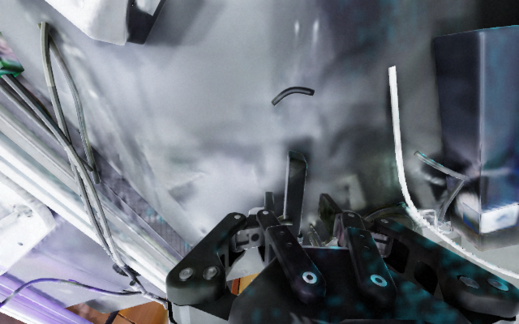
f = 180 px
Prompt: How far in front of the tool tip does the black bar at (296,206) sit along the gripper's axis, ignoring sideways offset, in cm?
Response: 1.8 centimetres forward.

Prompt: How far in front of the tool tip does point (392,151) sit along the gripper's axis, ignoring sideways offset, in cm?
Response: 2.8 centimetres forward.

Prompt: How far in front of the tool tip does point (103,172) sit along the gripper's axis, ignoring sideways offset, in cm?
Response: 2.0 centimetres forward.

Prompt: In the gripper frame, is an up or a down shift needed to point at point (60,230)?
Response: Shift down.

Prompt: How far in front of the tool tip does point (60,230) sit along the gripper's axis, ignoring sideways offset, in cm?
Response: 3.3 centimetres forward.

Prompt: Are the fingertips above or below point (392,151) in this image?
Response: In the image, the fingertips are below point (392,151).

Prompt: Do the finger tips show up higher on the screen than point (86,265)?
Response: Yes.

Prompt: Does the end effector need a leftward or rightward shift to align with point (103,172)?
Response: Left, judging by the image.

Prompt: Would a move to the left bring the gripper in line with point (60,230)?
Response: yes

